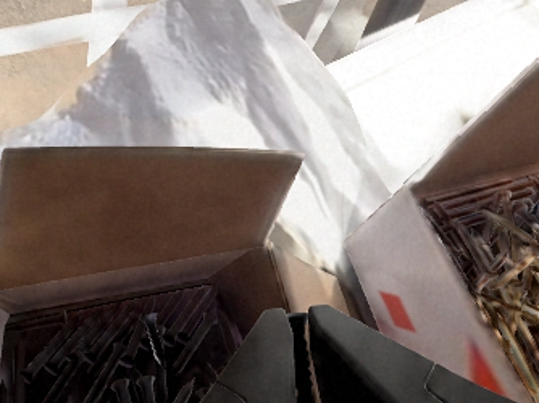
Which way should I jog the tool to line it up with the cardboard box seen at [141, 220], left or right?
left
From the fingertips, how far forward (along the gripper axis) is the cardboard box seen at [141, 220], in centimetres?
2.3 cm
